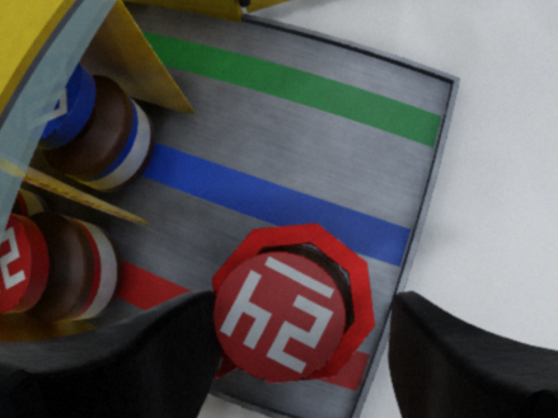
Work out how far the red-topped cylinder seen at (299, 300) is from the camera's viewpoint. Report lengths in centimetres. Estimated at 9.4 centimetres.
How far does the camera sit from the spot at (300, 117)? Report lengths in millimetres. Looks like 164 millimetres.
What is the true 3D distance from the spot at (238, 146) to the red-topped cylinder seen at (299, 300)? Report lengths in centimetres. Roughly 8.8 centimetres.
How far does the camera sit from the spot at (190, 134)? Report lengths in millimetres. Estimated at 168 millimetres.
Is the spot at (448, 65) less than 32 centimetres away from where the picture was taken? Yes
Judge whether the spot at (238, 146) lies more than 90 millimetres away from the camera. Yes
